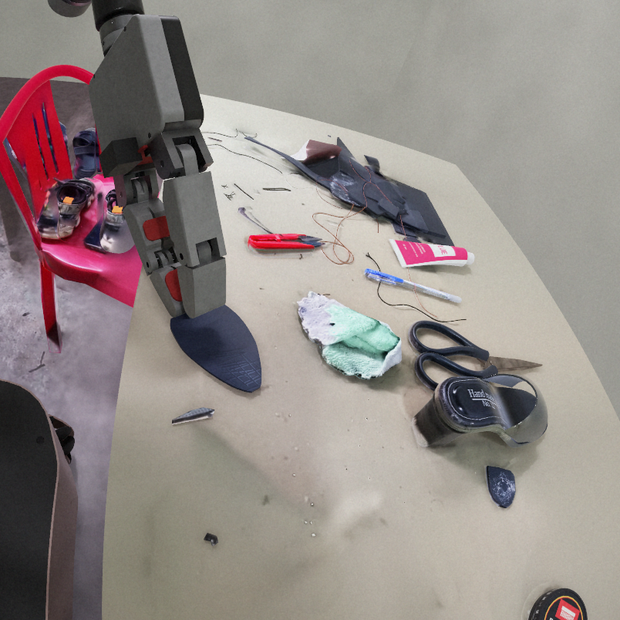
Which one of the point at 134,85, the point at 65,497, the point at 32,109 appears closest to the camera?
the point at 134,85

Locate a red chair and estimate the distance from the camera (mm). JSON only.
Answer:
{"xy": [124, 275], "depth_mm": 694}

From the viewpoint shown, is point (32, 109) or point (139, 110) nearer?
point (139, 110)

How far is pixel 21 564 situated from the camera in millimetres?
356

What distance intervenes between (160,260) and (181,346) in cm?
8.9

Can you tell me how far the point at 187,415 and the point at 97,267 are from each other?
499 mm

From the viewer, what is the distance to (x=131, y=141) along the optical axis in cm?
29.9

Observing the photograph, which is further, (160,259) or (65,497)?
(65,497)

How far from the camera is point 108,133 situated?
0.338m

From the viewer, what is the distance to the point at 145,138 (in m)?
0.292

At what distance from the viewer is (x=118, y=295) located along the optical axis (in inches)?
27.22

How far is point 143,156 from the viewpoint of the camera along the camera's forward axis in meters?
0.321

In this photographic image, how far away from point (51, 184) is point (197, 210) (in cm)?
62.1

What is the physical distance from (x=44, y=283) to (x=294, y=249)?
1.853 ft

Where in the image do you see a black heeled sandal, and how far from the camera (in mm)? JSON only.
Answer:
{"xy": [505, 419], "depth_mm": 391}

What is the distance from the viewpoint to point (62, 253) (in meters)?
0.670

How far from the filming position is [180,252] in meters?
0.316

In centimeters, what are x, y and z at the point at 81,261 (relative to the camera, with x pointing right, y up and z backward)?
(-43.0, 8.8, -67.7)

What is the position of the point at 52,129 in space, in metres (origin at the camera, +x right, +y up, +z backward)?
(-0.550, 0.381, -0.683)

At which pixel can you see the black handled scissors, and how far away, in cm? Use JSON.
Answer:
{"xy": [495, 366], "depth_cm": 47.3}
